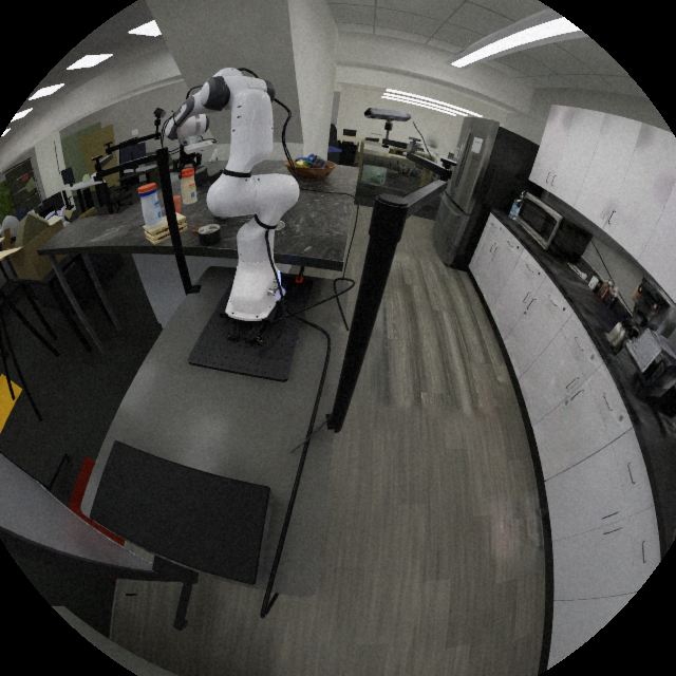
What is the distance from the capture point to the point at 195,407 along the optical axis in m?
0.616

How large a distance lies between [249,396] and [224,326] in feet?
0.862

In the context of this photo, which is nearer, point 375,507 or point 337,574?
point 337,574

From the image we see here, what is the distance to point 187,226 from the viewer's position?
37.33 inches

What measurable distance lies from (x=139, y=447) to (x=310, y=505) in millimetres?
441

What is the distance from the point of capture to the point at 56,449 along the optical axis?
0.978 m

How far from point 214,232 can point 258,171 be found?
1158 mm

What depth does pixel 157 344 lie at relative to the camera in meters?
0.728

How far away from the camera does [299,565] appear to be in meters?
0.404

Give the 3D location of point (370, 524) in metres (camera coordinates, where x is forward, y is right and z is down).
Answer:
(1.117, 0.160, 0.925)

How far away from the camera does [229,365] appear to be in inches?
27.67

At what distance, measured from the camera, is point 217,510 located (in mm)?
393

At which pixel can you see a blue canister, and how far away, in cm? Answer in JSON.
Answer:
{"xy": [155, 212], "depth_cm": 78.0}

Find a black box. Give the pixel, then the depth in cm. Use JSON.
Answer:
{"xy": [150, 501], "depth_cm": 37.0}

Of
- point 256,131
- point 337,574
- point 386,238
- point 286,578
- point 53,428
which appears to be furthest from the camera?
point 53,428

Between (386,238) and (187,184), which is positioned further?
(187,184)

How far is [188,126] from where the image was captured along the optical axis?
2.218 ft

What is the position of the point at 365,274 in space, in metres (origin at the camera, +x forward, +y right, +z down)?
(0.326, 0.034, -0.079)

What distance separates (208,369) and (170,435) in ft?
0.722
